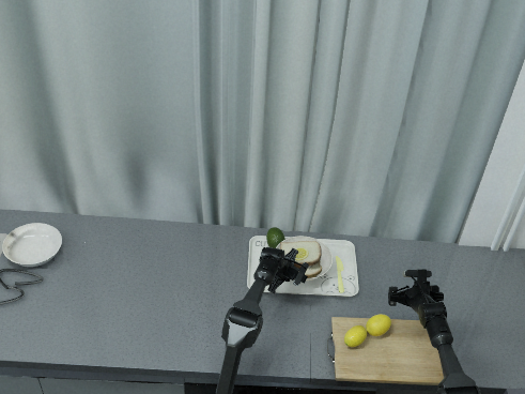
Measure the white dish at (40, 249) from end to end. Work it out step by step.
True size ≈ 19.3 cm
Endpoints: (2, 244), (60, 244)
Size in pixels = 60 − 2 = 58 px
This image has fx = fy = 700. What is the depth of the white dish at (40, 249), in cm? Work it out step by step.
Depth = focal length × true size / size in pixels = 700 × 19.3 / 58 = 232.9 cm
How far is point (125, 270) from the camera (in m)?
2.371
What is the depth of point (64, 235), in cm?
247.6
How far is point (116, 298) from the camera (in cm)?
228.7
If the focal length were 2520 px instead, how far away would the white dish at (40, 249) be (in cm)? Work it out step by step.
Depth = focal length × true size / size in pixels = 2520 × 19.3 / 58 = 838.6 cm
